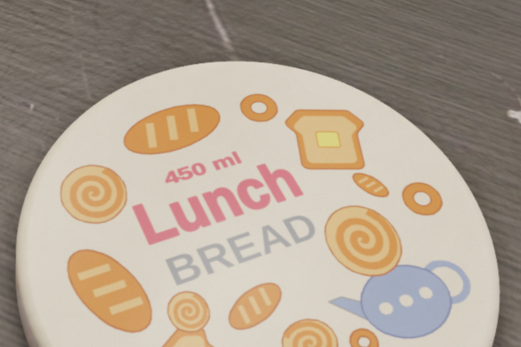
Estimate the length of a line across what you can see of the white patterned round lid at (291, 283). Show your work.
True size ≈ 12.9 cm
Edges: (15, 283), (499, 283)
Size in the image = 499 - 15 = 484 px
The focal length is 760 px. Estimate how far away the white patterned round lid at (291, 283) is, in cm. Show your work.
Distance = focal length × true size / size in the image = 760 × 12.9 / 484 = 20.3 cm
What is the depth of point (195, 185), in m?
0.219
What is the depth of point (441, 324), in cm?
19.9
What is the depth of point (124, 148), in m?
0.225
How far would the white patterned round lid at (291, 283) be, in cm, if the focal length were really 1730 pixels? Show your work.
Distance = focal length × true size / size in the image = 1730 × 12.9 / 484 = 46.1 cm
